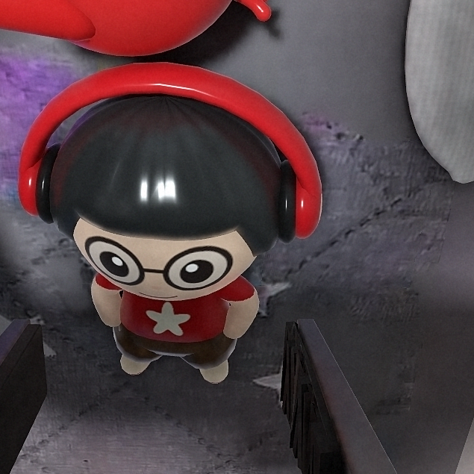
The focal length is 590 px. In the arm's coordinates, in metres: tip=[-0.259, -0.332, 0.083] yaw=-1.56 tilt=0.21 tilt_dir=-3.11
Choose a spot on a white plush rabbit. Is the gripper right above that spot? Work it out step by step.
White plush rabbit: at (450, 67)
Going straight down, the gripper lands at: (167, 315)
Error right in the picture ≈ 0.066 m
Error up in the picture ≈ 0.063 m
Picture right, in the arm's axes = (cos(yaw), sin(yaw)) = (cos(-1.56), sin(-1.56)) = (0.011, -1.000)
Picture up, in the arm's axes = (-sin(yaw), cos(yaw)) = (1.000, 0.011)
Move = error right · picture right + error up · picture up = 0.066 · (0.011, -1.000) + 0.063 · (1.000, 0.011) = (0.064, -0.065) m
New position = tip + move = (-0.259, -0.332) + (0.064, -0.065) = (-0.195, -0.397) m
Length of the move = √(0.064² + (-0.065)²) = 0.091 m
Lined up (within 0.02 m)? 0.091 ≥ 0.02, so no
